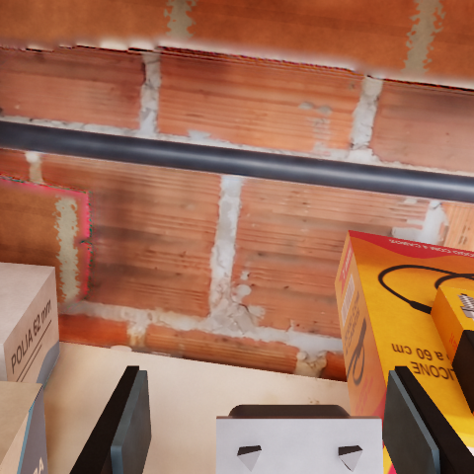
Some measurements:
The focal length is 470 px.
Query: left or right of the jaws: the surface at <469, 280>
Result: right
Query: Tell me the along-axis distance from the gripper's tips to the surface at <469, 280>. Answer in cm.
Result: 16.5
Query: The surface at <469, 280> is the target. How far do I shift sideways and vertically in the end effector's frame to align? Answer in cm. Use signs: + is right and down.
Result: [15.2, 2.1]
